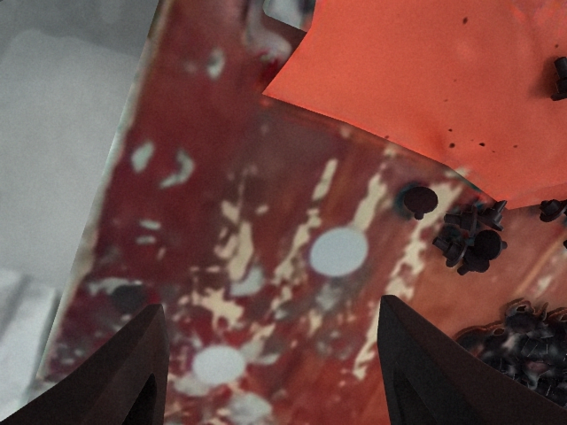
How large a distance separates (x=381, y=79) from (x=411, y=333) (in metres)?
0.11

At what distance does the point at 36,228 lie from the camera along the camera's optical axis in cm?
33.1

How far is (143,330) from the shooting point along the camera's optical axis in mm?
95

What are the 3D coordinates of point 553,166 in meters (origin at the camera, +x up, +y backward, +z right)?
(0.019, -0.210, 0.110)

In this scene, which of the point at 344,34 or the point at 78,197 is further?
the point at 78,197

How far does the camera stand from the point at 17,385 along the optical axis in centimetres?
38.0

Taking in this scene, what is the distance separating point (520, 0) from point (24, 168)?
0.29m

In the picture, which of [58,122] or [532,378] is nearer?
[532,378]

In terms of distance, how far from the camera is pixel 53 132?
329 mm

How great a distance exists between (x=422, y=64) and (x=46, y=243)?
10.36 inches

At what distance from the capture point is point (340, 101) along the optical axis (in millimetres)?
185

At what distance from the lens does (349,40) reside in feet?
0.56

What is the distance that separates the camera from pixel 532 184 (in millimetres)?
219

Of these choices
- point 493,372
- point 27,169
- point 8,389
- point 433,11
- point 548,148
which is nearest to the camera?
point 493,372

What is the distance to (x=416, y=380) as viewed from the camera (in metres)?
0.09

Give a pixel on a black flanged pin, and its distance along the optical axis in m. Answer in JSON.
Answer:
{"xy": [470, 219], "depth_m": 0.224}

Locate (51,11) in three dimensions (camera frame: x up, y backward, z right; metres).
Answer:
(0.146, -0.373, -0.168)

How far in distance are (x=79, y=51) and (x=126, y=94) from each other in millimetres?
40
